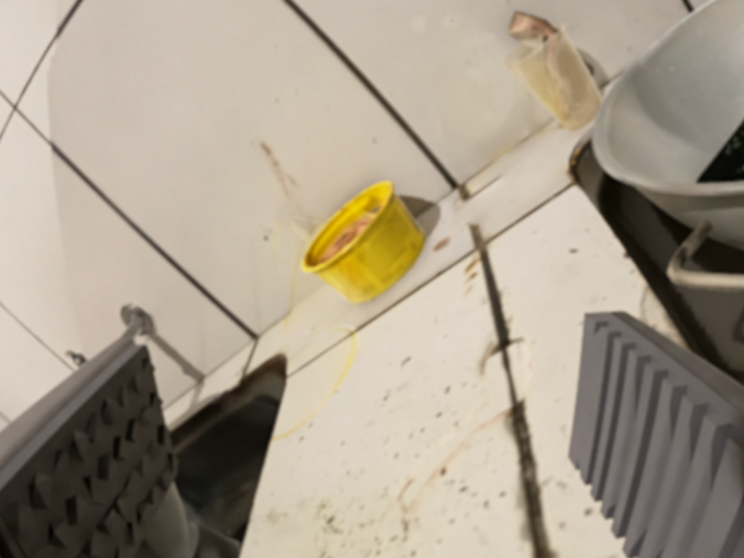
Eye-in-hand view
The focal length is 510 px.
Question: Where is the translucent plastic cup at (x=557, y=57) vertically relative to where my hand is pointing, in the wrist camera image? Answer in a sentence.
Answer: You need 12.5 cm up.

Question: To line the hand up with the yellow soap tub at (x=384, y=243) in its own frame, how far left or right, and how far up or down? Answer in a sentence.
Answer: The gripper should go 1.4 cm right and 4.4 cm down.

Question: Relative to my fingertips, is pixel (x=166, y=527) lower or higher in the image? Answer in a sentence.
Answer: Pixel (x=166, y=527) is lower in the image.

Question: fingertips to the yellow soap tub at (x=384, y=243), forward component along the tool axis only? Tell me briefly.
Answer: Something like 37.5 cm.

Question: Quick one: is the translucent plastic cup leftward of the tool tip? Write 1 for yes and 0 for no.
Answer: 0

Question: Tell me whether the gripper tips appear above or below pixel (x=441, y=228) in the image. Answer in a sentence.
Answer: The gripper tips appear below pixel (x=441, y=228) in the image.

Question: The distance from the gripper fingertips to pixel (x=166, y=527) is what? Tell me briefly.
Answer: About 44.4 cm.

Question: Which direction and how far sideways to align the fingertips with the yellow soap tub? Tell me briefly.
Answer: Looks like 1.4 cm right.

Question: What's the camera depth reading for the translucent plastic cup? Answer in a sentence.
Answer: The depth is 37.1 cm.

